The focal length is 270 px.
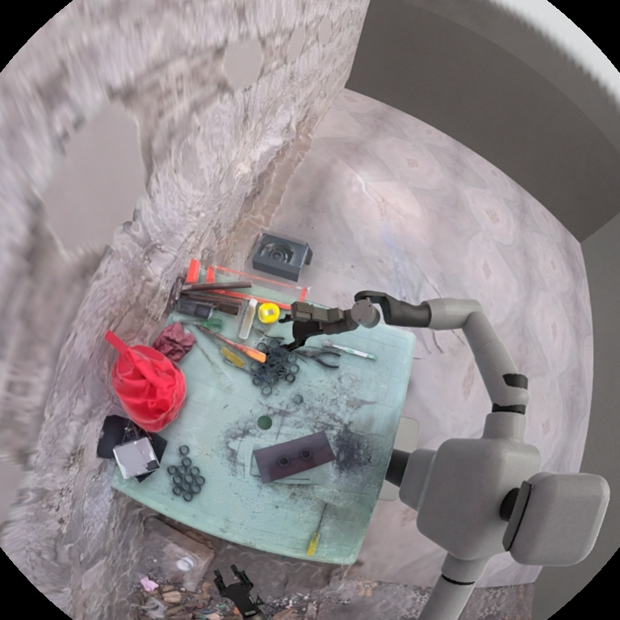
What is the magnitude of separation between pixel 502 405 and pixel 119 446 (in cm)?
97.9

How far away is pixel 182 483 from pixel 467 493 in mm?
755

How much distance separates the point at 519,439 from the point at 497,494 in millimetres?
126

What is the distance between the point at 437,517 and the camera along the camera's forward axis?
404mm

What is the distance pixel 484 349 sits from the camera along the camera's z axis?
551 mm

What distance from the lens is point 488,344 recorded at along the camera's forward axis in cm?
55.1

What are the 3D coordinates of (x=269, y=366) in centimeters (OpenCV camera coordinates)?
(-12.4, 17.0, 79.8)

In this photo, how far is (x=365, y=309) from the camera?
634 millimetres

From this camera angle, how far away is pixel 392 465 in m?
0.763

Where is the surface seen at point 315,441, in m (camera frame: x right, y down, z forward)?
(0.016, 0.398, 0.750)

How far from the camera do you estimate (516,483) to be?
0.330 m

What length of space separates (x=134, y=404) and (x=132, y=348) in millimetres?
139

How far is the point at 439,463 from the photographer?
1.631 feet

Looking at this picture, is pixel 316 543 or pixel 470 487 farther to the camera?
pixel 316 543

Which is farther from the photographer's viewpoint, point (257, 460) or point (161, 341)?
point (161, 341)

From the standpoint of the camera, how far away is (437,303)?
657 mm

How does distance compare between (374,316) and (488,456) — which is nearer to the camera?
(488,456)
